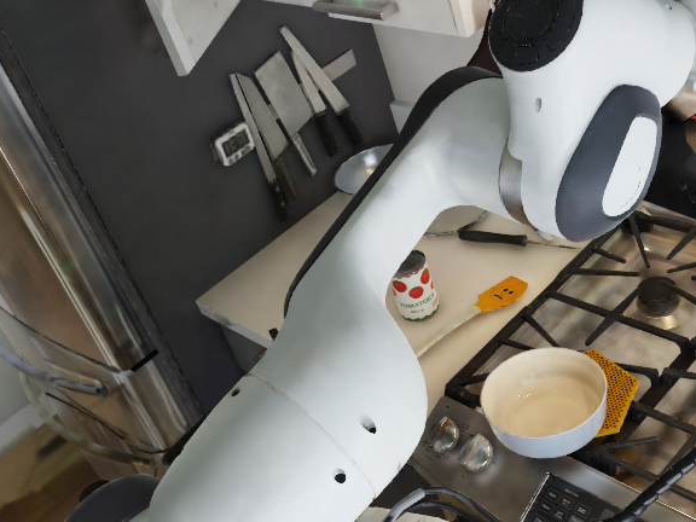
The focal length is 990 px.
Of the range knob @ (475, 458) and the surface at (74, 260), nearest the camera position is the range knob @ (475, 458).
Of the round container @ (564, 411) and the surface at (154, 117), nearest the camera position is the round container @ (564, 411).
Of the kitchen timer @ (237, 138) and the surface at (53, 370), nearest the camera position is the kitchen timer @ (237, 138).
